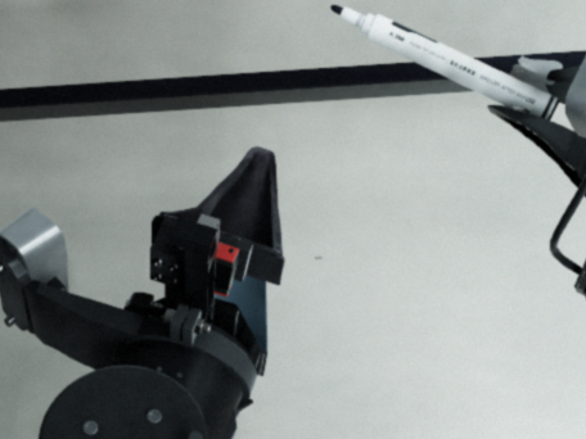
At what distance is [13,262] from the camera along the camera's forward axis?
587 mm

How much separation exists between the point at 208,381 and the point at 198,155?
1.019 meters

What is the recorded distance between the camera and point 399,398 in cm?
147.0

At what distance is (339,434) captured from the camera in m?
1.469

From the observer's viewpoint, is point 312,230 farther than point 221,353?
Yes

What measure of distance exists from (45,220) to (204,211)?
7.1cm

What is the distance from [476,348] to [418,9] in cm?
42.4

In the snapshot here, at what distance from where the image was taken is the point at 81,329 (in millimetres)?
592

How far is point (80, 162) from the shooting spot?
5.227ft

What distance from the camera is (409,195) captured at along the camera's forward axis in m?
1.528

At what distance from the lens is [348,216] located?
1.531 metres

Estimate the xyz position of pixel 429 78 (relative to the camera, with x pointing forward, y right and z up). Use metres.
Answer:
(1.225, 0.130, 0.134)

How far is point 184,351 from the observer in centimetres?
57.1

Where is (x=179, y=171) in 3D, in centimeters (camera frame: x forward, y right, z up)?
(157.3, -13.7, 5.8)

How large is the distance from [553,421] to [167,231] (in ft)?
3.161

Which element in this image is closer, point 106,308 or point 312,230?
point 106,308
